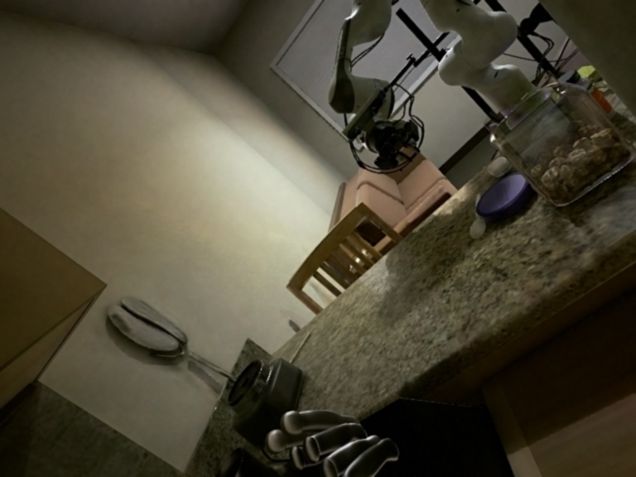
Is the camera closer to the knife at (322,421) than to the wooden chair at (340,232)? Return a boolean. true
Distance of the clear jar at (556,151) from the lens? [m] 0.504 meters
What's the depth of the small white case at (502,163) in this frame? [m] 0.762 meters
